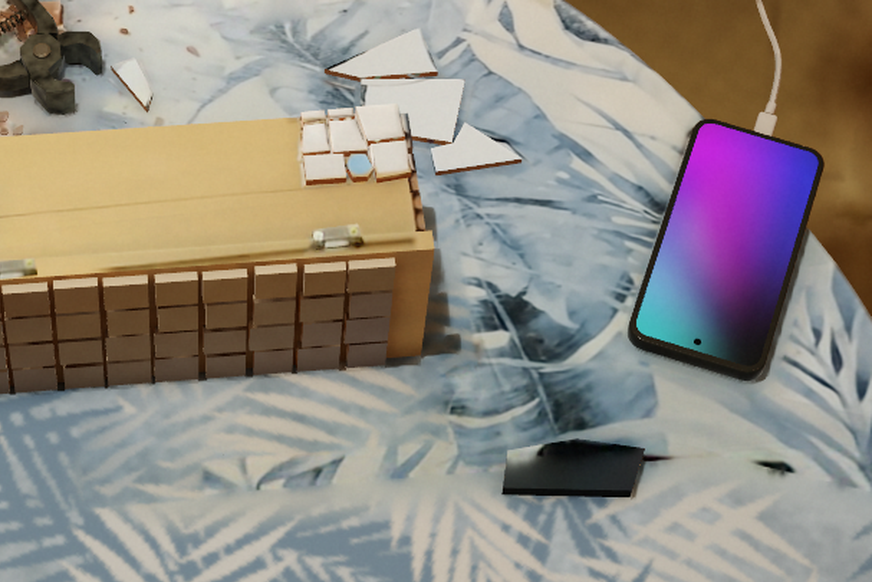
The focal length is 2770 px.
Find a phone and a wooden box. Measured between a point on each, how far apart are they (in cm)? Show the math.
Phone: pixel (750, 242), depth ≈ 151.9 cm
Wooden box: pixel (145, 219), depth ≈ 140.1 cm
Offset across the image ≈ 32.4 cm
Depth offset = 151.9 − 140.1 = 11.8 cm
Distance = √(offset across the image² + depth offset²) = √(32.4² + 11.8²) = 34.5 cm
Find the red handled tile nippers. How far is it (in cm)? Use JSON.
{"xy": [35, 69], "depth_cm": 155.2}
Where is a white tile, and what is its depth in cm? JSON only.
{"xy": [466, 150], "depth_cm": 155.2}
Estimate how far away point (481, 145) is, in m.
1.55
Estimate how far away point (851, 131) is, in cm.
246.6
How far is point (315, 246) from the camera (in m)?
1.39
